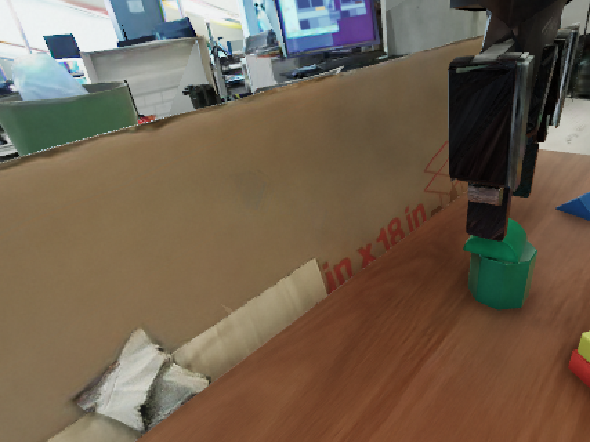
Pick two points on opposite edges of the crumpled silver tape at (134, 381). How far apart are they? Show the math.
Actual size ≈ 4.7 cm
Edges: (110, 365), (172, 412)
Apparent size = √((172 − 110)² + (412 − 365)²) = 78 px
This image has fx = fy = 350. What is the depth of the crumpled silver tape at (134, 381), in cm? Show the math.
Depth = focal length × actual size / apparent size = 350 × 4.7 / 78 = 21.1 cm
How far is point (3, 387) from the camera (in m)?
0.173
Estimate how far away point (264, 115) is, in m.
0.254
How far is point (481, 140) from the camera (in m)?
0.155
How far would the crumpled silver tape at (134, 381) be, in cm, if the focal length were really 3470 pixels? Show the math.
Depth = focal length × actual size / apparent size = 3470 × 4.7 / 78 = 209.1 cm
